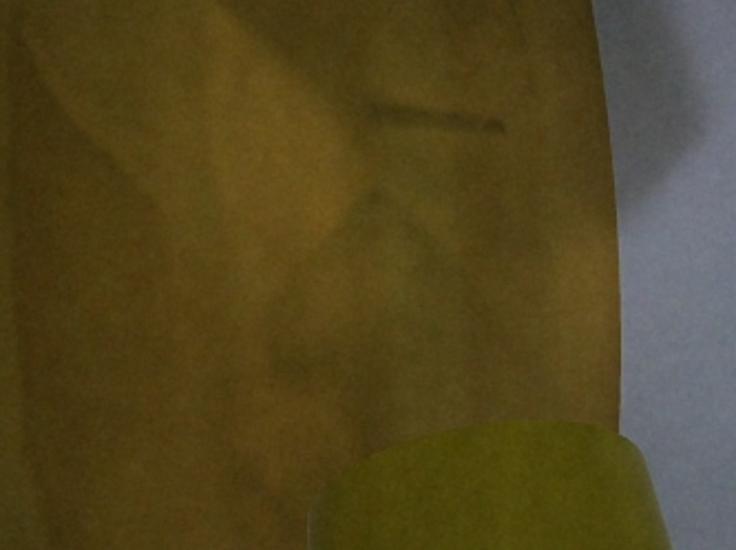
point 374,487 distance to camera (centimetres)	16.4
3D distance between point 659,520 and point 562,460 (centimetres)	4.1
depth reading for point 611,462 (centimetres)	16.0
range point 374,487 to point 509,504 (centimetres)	3.9
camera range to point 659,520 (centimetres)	15.8
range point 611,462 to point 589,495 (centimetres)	1.7
